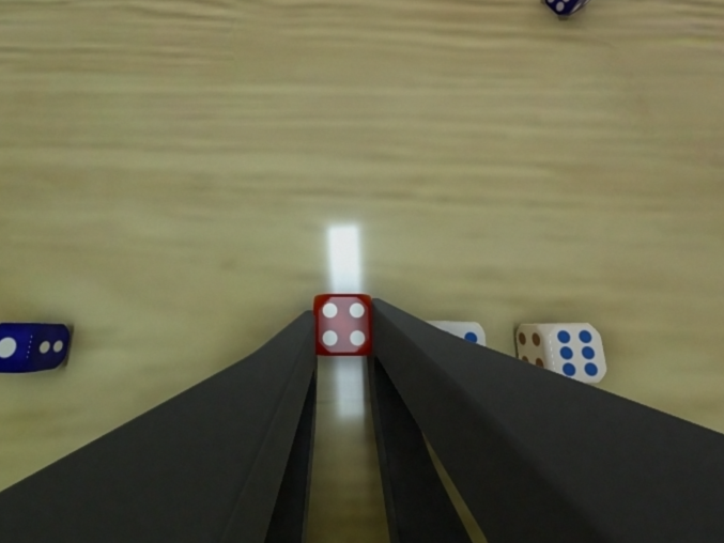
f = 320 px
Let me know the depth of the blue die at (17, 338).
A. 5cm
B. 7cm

B

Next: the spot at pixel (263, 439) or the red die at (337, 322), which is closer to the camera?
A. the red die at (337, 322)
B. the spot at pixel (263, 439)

B

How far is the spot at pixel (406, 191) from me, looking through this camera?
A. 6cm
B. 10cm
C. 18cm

B

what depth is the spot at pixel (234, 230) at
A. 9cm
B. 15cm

A

